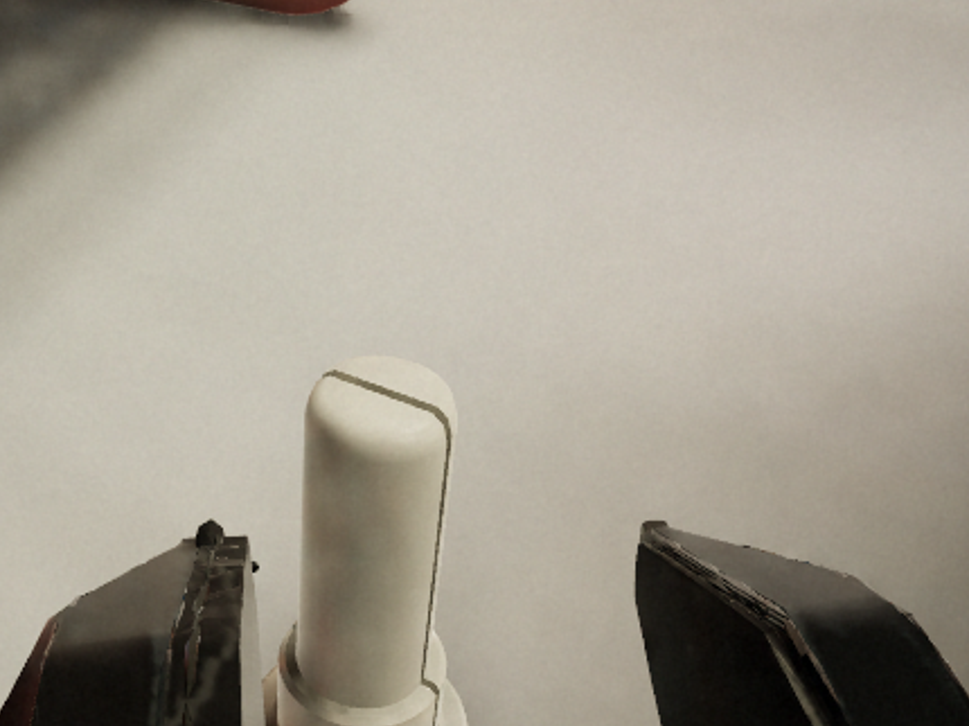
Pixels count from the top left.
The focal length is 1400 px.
- Is the pointing axis of your fingers within 5 cm of the point at (898, 533)? (Y/N)
- N
- Could you tell me how far to the left or right the point at (807, 131) is from the fingers (cm)?
- Right: 10.6 cm
- Moving forward 4.6 cm along where it's aimed, does the hand stay short of the point at (898, 533)? (Y/N)
- Y
- Approach-axis distance from fingertips to the point at (807, 131), please. [cm]
- 21.3 cm
